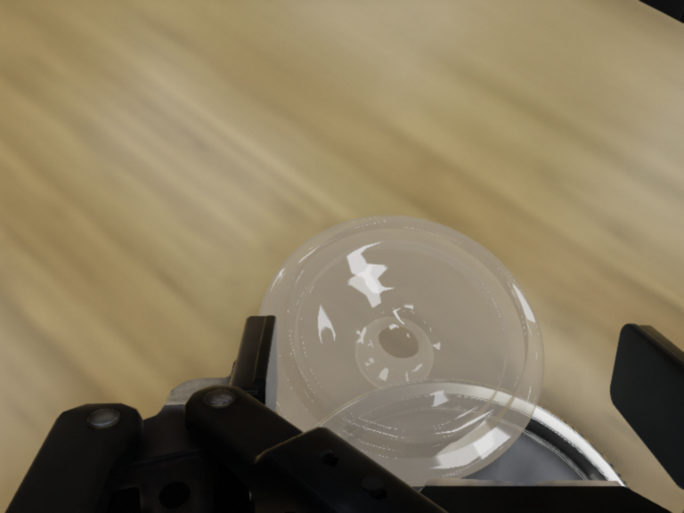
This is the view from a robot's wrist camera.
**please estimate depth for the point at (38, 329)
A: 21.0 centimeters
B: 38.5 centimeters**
A

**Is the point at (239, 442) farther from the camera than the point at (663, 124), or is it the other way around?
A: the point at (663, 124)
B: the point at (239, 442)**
A

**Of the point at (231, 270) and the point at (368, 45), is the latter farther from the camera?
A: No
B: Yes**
B

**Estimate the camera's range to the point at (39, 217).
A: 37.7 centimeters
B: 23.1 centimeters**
B

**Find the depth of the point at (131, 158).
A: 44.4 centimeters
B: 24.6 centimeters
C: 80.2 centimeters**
B

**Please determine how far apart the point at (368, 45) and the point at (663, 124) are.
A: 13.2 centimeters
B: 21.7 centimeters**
A

